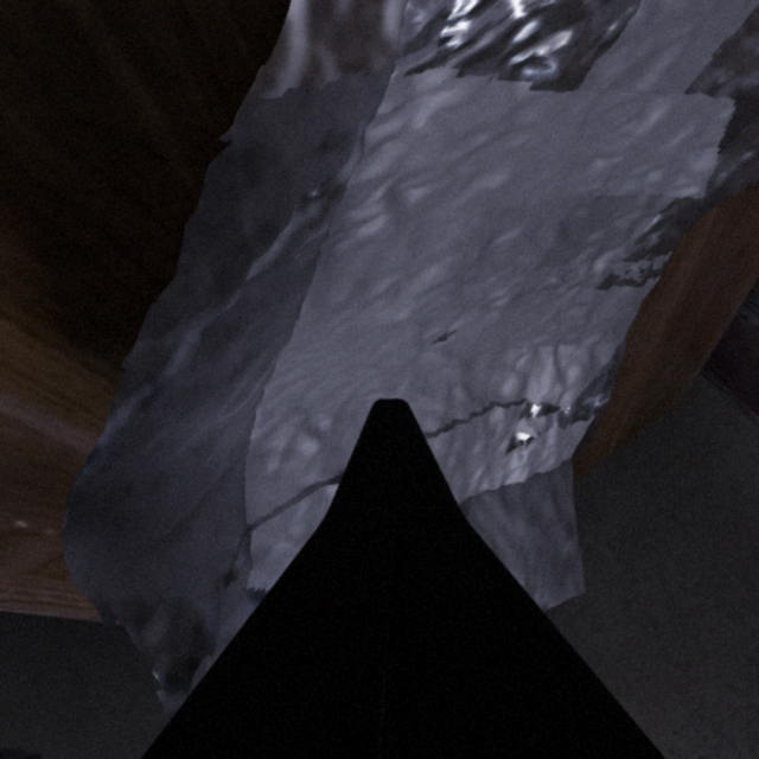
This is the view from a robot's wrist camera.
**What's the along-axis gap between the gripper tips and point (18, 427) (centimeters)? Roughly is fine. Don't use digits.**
Twelve centimetres

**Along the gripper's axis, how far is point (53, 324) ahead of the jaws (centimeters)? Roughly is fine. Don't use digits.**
Twelve centimetres

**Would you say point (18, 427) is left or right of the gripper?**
Left

